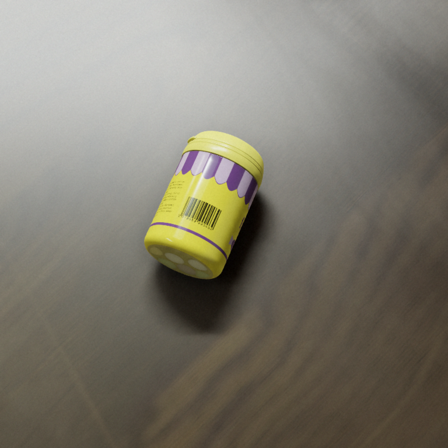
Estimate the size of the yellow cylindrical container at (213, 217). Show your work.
Physical size ≈ 10.1 cm
Opposite edges: (176, 271), (235, 137)
Size in the image = √((235 − 176)² + (271 − 137)²) = 146 px
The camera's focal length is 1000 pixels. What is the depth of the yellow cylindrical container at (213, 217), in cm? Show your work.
Depth = focal length × physical size ÷ size in the image = 1000 × 10.1 ÷ 146 = 69.2 cm
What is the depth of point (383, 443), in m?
0.67
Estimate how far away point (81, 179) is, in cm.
73.1
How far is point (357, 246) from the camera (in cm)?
71.7
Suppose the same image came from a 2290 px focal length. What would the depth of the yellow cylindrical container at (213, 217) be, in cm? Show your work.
Depth = focal length × physical size ÷ size in the image = 2290 × 10.1 ÷ 146 = 158.4 cm
